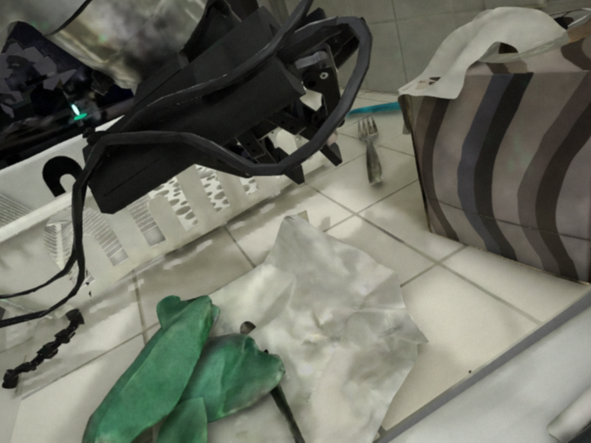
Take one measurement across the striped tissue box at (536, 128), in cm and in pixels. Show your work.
True span ≈ 15.7 cm
Opposite edges: (536, 9), (536, 270)
Span in the image = 270 - 9 = 261 px
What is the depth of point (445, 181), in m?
0.284
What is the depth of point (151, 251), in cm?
42.8
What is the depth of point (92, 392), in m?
0.306
